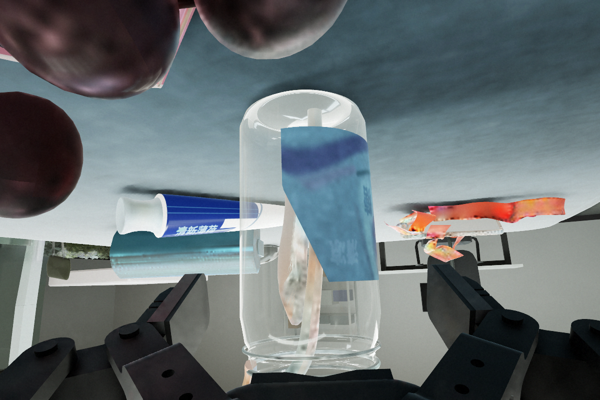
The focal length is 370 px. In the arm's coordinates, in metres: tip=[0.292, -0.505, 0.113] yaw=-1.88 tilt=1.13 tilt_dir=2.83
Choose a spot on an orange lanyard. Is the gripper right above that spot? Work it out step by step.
Orange lanyard: at (442, 227)
Where the gripper would land: (310, 165)
Offset right in the image ≈ 0.135 m
Offset up in the image ≈ -0.234 m
Image right, in the arm's axes = (cos(yaw), sin(yaw)) = (cos(-1.88), sin(-1.88)) = (-0.304, -0.953)
Image up, in the arm's axes = (-sin(yaw), cos(yaw)) = (0.953, -0.304)
Move = offset right × image right + offset up × image up = 0.135 × (-0.304, -0.953) + (-0.234) × (0.953, -0.304) = (-0.264, -0.058) m
Target = tip + move = (0.292, -0.505) + (-0.264, -0.058) = (0.028, -0.563) m
Length of the move = √((-0.264)² + (-0.058)²) = 0.270 m
Lined up (within 0.02 m)? 0.270 ≥ 0.02, so no
